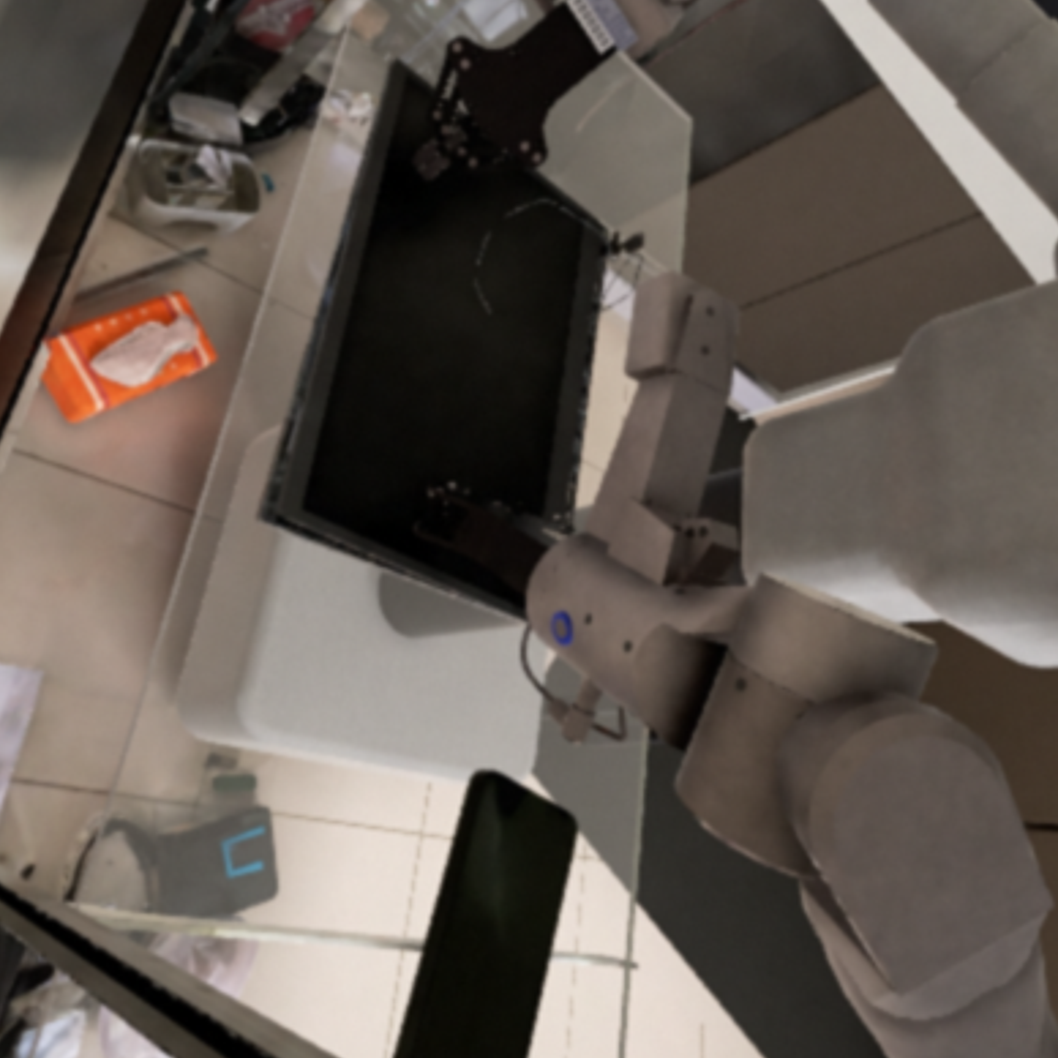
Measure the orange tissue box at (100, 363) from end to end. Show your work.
Real size: about 22.5 cm
Edge pixels: (46, 386), (198, 322)
Apparent size = sqrt((198 - 46)^2 + (386 - 322)^2) = 165 px
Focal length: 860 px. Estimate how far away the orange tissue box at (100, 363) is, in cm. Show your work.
Distance from the camera = focal length * real size / apparent size = 860 * 22.5 / 165 = 117.3 cm
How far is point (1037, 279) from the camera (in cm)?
176.5
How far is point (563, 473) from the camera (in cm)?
58.8
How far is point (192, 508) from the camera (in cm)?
131.7
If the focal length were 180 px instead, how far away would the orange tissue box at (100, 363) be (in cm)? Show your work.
Distance from the camera = focal length * real size / apparent size = 180 * 22.5 / 165 = 24.5 cm
